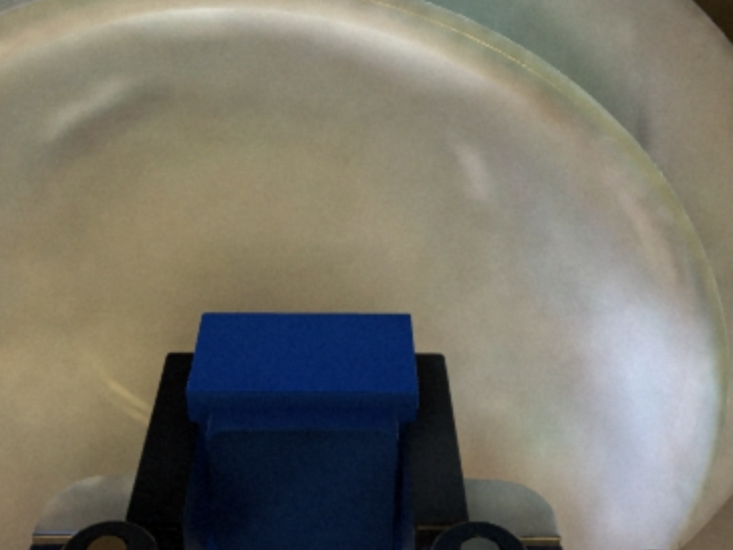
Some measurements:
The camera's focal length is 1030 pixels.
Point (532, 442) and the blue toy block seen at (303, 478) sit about 0.056 m from each other.
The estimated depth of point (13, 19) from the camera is 0.115 m.
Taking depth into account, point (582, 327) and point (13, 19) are 0.100 m apart.
